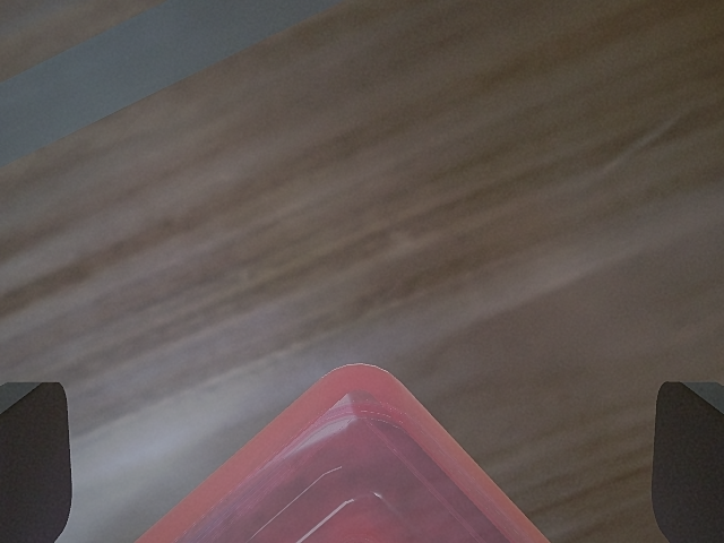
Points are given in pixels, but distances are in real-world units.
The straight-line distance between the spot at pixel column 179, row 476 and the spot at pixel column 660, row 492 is 12 cm.
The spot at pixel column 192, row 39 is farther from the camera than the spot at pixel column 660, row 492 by 7 cm.
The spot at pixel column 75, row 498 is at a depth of 20 cm.
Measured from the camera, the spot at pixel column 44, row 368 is 20 cm away.
